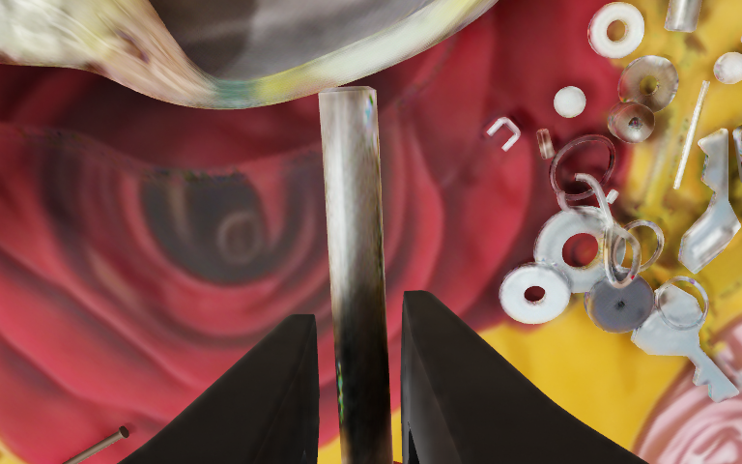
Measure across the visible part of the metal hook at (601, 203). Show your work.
Physical span ≈ 4.7 cm
Edges: (567, 142), (640, 271)
Span in the image = √((640 − 567)² + (271 − 142)²) = 148 px
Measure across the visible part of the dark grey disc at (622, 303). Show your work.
Physical span ≈ 2.1 cm
Edges: (584, 306), (654, 302)
Span in the image = √((654 − 584)² + (306 − 302)²) = 70 px
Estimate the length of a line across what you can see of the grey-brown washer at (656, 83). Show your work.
Physical span ≈ 1.7 cm
Edges: (622, 72), (677, 91)
Span in the image = √((677 − 622)² + (91 − 72)²) = 58 px
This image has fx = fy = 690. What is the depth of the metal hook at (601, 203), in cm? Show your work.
Depth = focal length × physical span ÷ span in the image = 690 × 4.7 ÷ 148 = 21.9 cm
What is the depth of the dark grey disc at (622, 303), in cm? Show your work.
Depth = focal length × physical span ÷ span in the image = 690 × 2.1 ÷ 70 = 20.7 cm
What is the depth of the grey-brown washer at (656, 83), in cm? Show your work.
Depth = focal length × physical span ÷ span in the image = 690 × 1.7 ÷ 58 = 20.2 cm
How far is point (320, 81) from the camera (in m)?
0.139
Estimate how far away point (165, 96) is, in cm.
14.0
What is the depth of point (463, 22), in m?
0.137
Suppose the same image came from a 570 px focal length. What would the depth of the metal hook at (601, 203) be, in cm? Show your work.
Depth = focal length × physical span ÷ span in the image = 570 × 4.7 ÷ 148 = 18.1 cm
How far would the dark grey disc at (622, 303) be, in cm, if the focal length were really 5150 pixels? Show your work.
Depth = focal length × physical span ÷ span in the image = 5150 × 2.1 ÷ 70 = 154.5 cm
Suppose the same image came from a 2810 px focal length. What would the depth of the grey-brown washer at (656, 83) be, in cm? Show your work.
Depth = focal length × physical span ÷ span in the image = 2810 × 1.7 ÷ 58 = 82.4 cm
